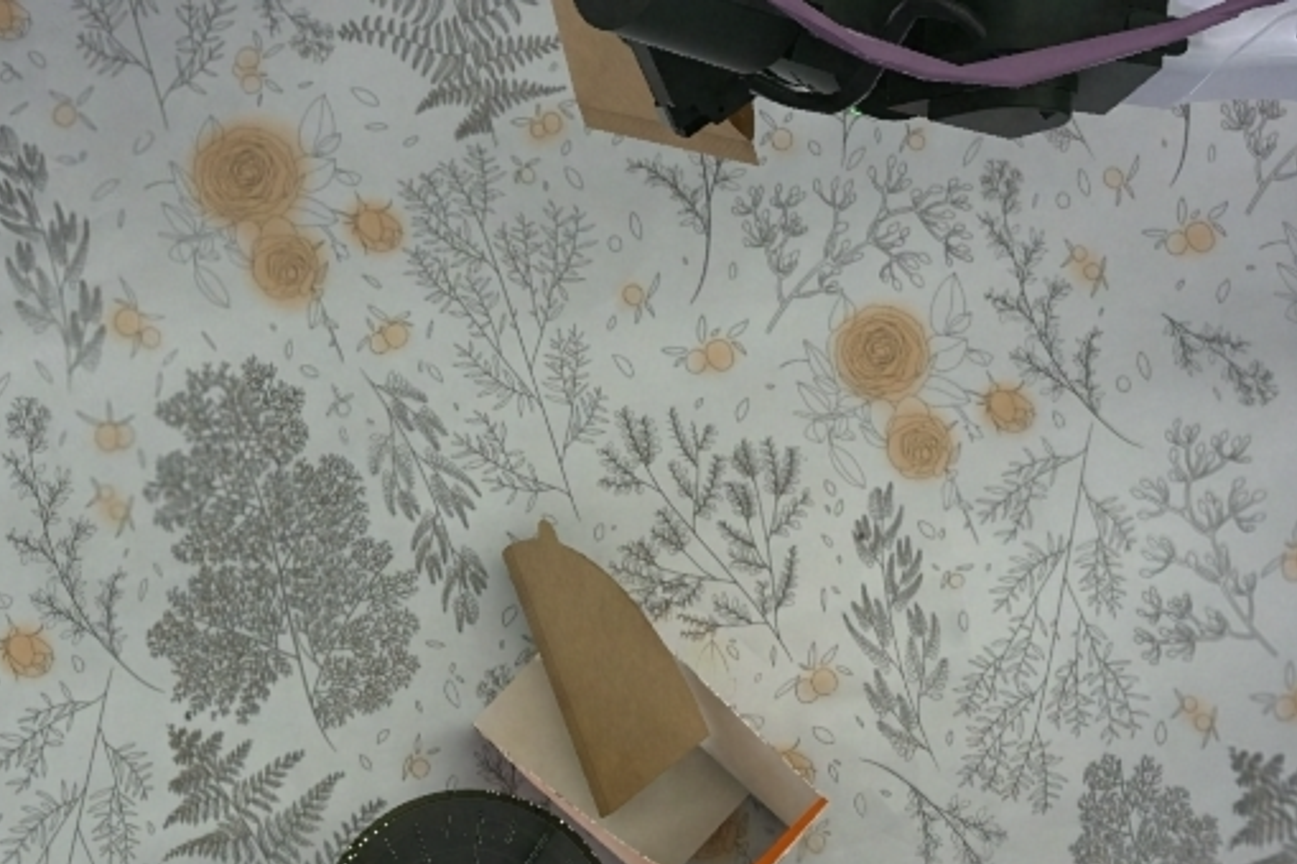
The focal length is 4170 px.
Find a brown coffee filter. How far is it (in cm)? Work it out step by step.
Location: (566, 615)
Endpoints: (569, 548), (655, 777)
Apparent size = sqrt((655 - 569)**2 + (777 - 548)**2) = 245 px
Physical size ~ 9.4 cm
Distance = focal length * physical size / apparent size = 4170 * 9.4 / 245 = 160.0 cm
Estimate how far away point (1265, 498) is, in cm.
167.9
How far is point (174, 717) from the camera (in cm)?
165.1
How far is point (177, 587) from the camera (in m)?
1.661
